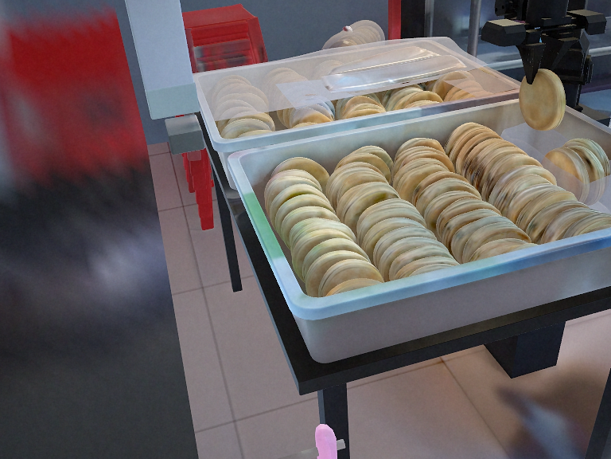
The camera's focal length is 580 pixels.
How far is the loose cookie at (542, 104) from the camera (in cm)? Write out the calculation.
True size ≈ 9.6 cm
Endpoints: (542, 68), (542, 130)
Size in the image = 130 - 68 = 62 px
Distance = focal length · true size / size in the image = 580 · 9.6 / 62 = 89.8 cm
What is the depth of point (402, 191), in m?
0.887
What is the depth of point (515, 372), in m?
1.567
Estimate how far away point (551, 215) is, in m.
0.756
